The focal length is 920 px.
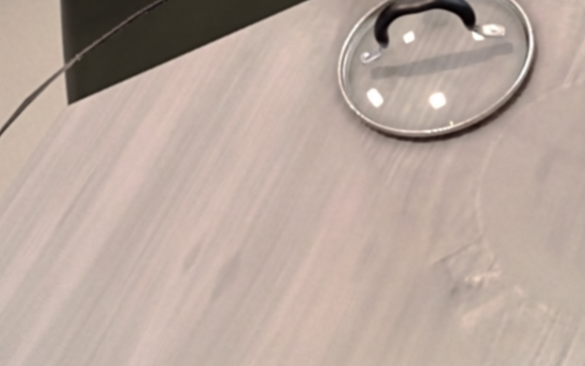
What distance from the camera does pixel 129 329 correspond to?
636 mm

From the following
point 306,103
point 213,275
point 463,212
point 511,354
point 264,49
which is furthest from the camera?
point 264,49

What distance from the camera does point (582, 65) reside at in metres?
0.63

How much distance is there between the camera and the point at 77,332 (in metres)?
0.65

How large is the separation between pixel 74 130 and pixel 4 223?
0.300ft

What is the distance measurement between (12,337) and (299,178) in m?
0.23

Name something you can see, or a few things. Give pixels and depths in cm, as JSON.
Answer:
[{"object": "glass lid", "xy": [428, 53], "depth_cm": 65.0}]

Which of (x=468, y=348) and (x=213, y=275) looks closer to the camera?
(x=468, y=348)

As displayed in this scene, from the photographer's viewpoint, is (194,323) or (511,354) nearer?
(511,354)

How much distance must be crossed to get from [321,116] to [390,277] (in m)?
0.15

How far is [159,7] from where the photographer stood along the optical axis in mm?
1166

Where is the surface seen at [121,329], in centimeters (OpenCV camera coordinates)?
(-11.5, 9.9, 63.8)

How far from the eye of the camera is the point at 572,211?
0.57m

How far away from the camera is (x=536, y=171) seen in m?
0.59

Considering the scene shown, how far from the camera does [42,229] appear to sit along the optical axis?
0.71 meters

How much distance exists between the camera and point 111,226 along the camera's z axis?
0.69m

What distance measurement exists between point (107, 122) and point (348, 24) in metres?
0.21

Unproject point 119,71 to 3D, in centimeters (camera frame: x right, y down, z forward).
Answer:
(-20.5, -13.2, 112.7)
